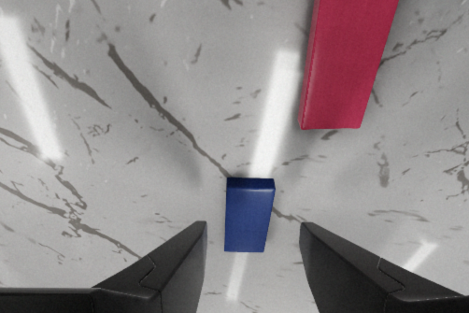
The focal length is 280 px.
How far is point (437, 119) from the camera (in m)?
0.098
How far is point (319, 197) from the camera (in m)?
0.122
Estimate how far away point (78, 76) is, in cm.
8.9
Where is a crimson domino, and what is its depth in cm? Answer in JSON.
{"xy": [366, 1], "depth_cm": 7.0}
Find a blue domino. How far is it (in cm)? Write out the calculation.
Pixel: (253, 195)
Endpoints: (225, 214), (270, 215)
Apparent size = √((270 - 225)² + (215 - 214)²) = 45 px
Physical size ≈ 2.0 cm
Depth = focal length × physical size / apparent size = 280 × 2.0 / 45 = 12.4 cm
